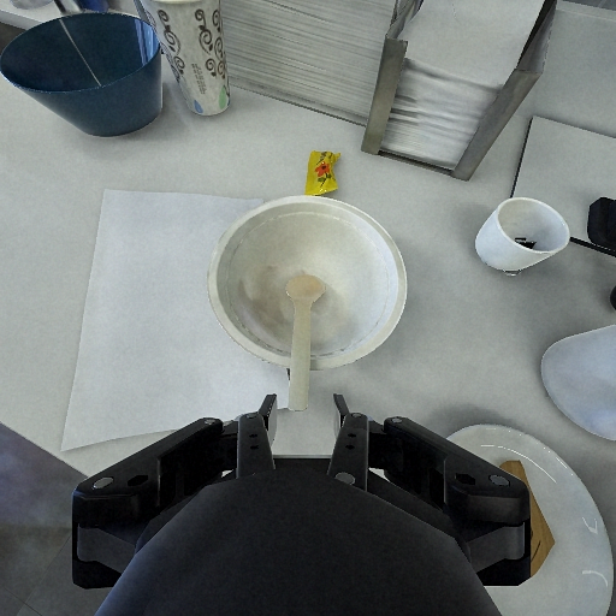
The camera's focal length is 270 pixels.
Q1. Pick the nearer of the blue bowl at (x=119, y=65) and the spoon at (x=300, y=291).
A1. The spoon is nearer.

Q2. I need to know if the napkin holder at (x=392, y=63) is closer than 20 inches to the camera.
A2. yes

Q3. From where this photo was taken, how far away is the yellow packet at (x=323, y=170)? I need it in inches.
A3. 12.4 inches or so.

Q4. How far does the spot at (x=185, y=36) lie from the point of view of this shot? I need it in inches.
A4. Roughly 11.3 inches from the viewpoint.

Q5. Is the white bowl at (x=248, y=311) or the white paper cup at (x=194, y=35) the nearer one?
A5. The white bowl is in front.

Q6. which is nearer, the white tea cup at (x=526, y=217) or the spot at (x=584, y=546)
A6. Pretty sure it's the spot at (x=584, y=546).

